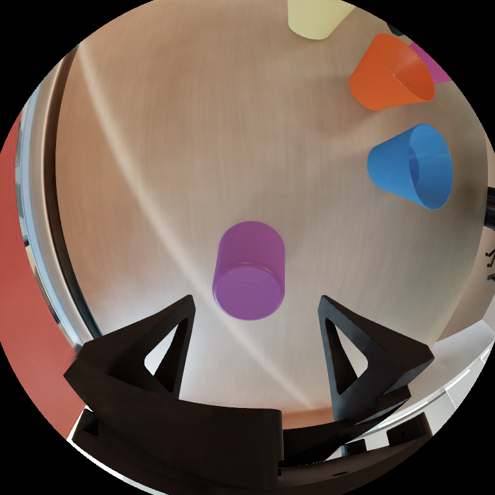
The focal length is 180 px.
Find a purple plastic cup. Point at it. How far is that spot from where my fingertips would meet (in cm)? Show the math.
Where the fingertips would meet: at (256, 304), depth ≈ 11.3 cm
Purple plastic cup: at (238, 288), depth ≈ 13.2 cm
Ahead = object depth − fingertip depth = 13.2 − 11.3 = 1.9 cm
Right of the fingertips ≈ -1.3 cm
Down from the fingertips ≈ -0.6 cm
Total distance = √(ahead² + right² + down²) = √(1.9² + (-1.3)² + (-0.6)²) = 2.4 cm
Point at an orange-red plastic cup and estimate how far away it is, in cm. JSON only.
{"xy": [366, 79], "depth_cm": 9.5}
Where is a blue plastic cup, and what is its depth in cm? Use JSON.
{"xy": [422, 160], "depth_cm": 11.8}
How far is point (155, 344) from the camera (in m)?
0.064
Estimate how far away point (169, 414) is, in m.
0.029
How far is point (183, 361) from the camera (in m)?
0.089
